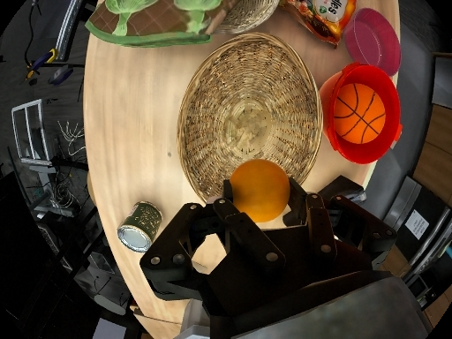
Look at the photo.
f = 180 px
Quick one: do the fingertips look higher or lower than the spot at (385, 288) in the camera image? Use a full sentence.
In the camera image, the fingertips appear higher than the spot at (385, 288).

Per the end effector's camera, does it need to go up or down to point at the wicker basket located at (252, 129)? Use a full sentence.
To line up on the wicker basket located at (252, 129), the camera view shows the gripper should go up.

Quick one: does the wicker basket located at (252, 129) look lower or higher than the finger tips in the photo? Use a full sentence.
In the photo, the wicker basket located at (252, 129) appears higher than the finger tips.

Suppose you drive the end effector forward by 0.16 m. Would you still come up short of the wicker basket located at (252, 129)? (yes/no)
no

